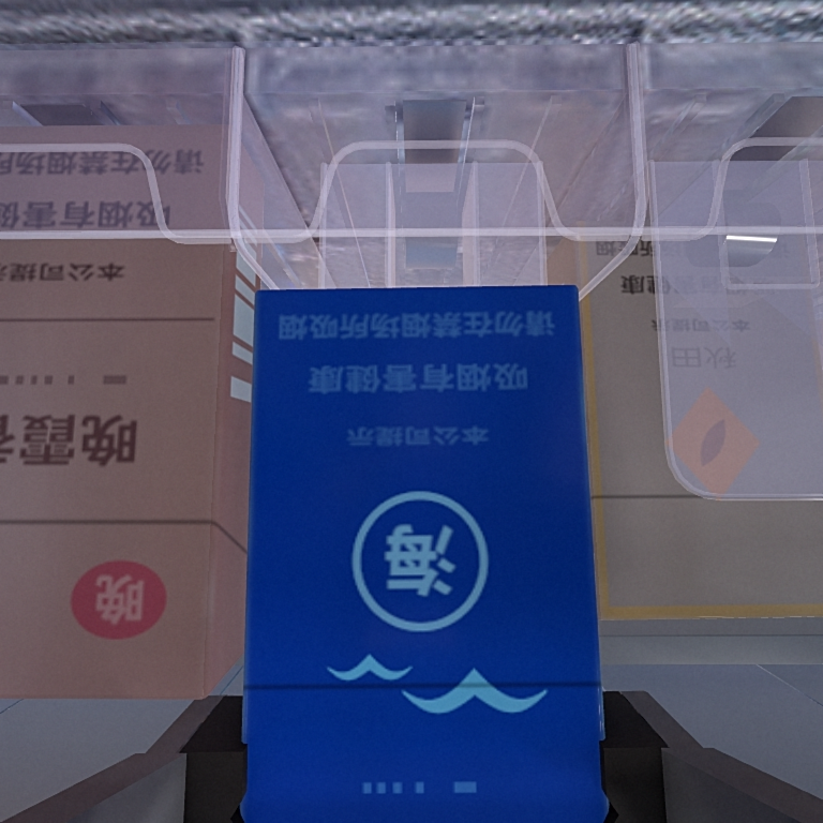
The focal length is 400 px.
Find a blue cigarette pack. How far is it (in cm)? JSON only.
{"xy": [487, 652], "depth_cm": 6.2}
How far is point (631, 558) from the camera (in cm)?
8.4
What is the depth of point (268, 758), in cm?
6.0
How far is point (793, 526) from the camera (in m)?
0.086
